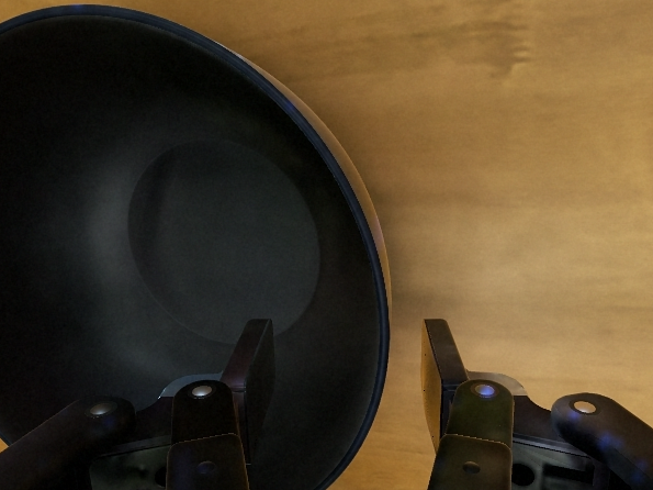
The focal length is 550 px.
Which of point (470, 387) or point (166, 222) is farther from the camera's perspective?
point (166, 222)

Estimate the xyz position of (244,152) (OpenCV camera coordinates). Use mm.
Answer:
(-31, -35, 211)

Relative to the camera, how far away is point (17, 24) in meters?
0.154

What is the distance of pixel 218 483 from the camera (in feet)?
0.267

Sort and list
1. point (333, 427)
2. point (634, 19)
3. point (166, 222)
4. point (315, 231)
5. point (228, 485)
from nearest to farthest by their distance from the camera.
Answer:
point (228, 485), point (634, 19), point (333, 427), point (315, 231), point (166, 222)

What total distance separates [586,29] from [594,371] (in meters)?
0.118

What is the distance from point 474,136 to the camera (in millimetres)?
186

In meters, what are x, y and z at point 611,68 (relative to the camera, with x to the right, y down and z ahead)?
(0.089, -0.055, 0.167)

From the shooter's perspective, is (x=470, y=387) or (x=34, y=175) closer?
(x=470, y=387)

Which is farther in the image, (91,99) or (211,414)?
(91,99)

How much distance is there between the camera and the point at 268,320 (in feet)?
0.503

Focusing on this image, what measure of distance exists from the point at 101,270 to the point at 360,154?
0.125 metres

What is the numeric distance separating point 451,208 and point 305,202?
2.14 inches

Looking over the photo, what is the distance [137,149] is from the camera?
224 millimetres

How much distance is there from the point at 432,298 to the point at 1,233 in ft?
0.552

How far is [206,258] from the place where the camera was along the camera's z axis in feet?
0.757

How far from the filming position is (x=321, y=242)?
21.1 centimetres

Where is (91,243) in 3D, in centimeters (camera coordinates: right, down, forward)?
(-9.9, -0.1, 24.0)

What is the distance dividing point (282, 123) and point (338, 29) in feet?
0.125

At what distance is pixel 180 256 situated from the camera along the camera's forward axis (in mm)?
235

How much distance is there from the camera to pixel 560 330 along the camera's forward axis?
195mm

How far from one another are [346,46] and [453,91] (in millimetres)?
41

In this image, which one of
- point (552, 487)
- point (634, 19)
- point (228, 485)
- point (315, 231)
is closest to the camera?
point (228, 485)
